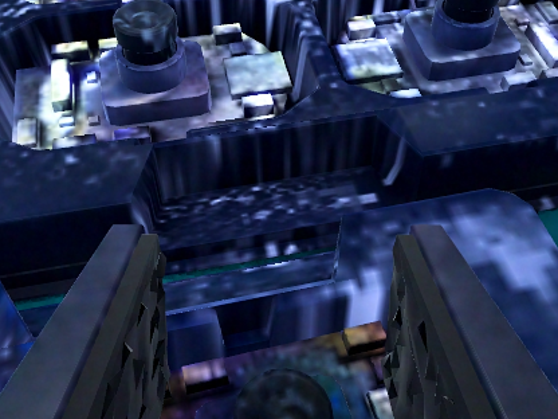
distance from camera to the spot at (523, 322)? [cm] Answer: about 11.9 cm
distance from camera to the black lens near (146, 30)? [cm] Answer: about 14.8 cm
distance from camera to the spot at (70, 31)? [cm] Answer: about 17.6 cm
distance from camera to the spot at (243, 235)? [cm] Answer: about 14.8 cm
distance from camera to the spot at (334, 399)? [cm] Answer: about 11.2 cm
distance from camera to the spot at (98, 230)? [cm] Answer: about 13.8 cm
